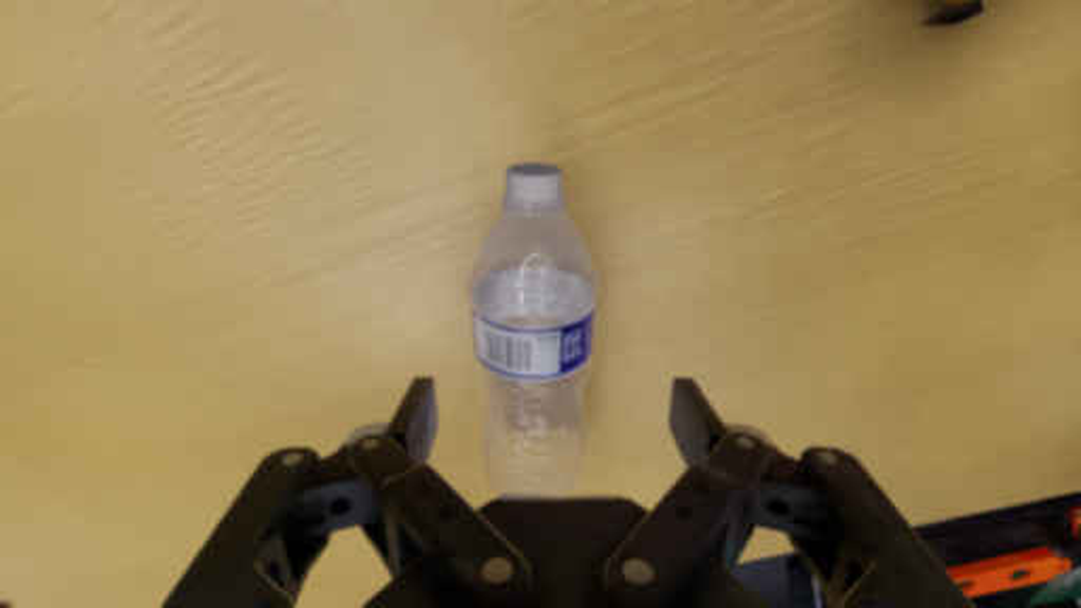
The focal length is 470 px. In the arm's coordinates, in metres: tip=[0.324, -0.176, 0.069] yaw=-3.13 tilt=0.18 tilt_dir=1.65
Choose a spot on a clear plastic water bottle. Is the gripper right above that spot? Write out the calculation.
Clear plastic water bottle: pixel (547, 256)
Going straight down, the gripper lands at: (550, 327)
Gap right in the picture: about -0.001 m
Gap up in the picture: about 0.032 m
Picture right, in the arm's axes = (cos(yaw), sin(yaw)) = (cos(-3.13), sin(-3.13)) = (-1.000, -0.012)
Picture up, in the arm's axes = (-sin(yaw), cos(yaw)) = (0.012, -1.000)
Move = gap right * picture right + gap up * picture up = -0.001 * (-1.000, -0.012) + 0.032 * (0.012, -1.000) = (0.001, -0.032) m
Goal = tip + move = (0.324, -0.176) + (0.001, -0.032) = (0.325, -0.208) m
Length of the move = sqrt(0.001^2 + (-0.032)^2) = 0.032 m
Lined up (within 0.02 m)? 0.032 >= 0.02, so no
